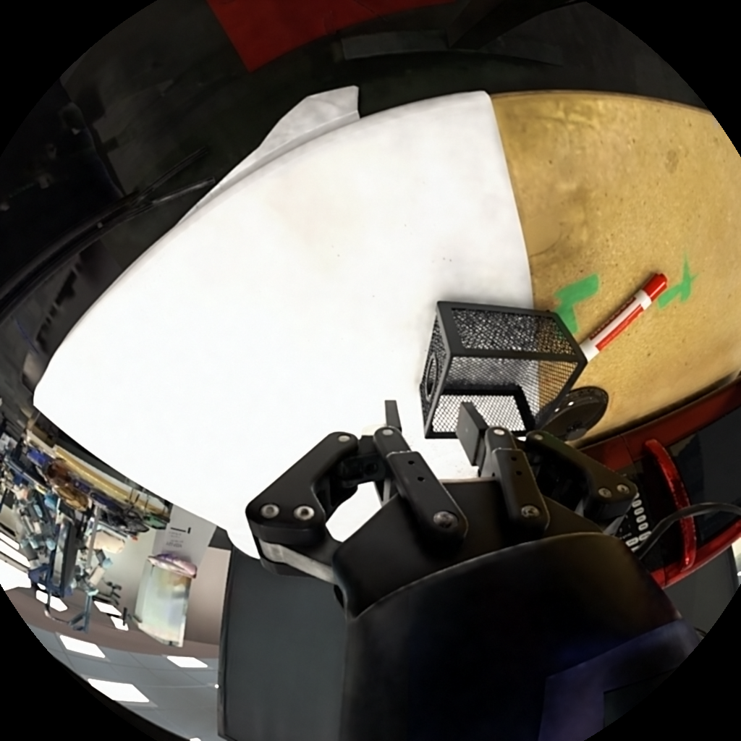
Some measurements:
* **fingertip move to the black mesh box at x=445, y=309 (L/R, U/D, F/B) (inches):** 0.8 to the right, 2.3 up and 2.2 forward
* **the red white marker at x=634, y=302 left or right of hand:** right
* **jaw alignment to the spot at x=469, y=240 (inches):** 1.4 to the right and 4.2 up
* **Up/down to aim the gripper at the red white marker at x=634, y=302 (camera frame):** up
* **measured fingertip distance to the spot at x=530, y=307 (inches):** 5.4
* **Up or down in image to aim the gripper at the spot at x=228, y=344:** up
